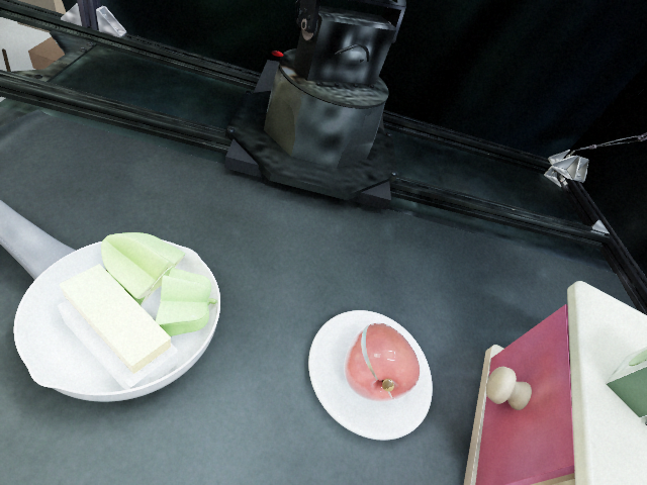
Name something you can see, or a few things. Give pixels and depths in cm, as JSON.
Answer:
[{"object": "toy fruit", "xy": [353, 368], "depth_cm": 24.9}, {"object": "white slab", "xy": [120, 374], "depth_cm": 21.6}, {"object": "green toy food", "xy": [180, 318], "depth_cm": 23.7}]

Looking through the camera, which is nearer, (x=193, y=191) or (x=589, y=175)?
(x=193, y=191)

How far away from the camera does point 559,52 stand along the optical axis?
488mm

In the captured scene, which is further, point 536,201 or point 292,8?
point 536,201

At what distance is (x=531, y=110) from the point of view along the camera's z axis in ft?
1.82

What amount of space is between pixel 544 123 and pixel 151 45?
0.59 metres

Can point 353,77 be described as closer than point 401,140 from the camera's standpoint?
Yes

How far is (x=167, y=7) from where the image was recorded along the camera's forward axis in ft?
1.58

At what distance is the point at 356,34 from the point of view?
35.2 centimetres

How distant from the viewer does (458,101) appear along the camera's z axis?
0.56m

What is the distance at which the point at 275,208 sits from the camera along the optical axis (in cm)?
38.3

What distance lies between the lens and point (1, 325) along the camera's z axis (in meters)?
0.24

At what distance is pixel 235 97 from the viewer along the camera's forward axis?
50.9 cm

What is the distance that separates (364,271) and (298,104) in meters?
0.18

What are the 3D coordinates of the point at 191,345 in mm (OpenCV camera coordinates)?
(-94, 73, 260)

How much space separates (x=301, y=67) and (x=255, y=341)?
10.63 inches

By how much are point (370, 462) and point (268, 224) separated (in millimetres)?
222

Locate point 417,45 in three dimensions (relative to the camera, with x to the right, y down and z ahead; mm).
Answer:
(132, -278, 516)
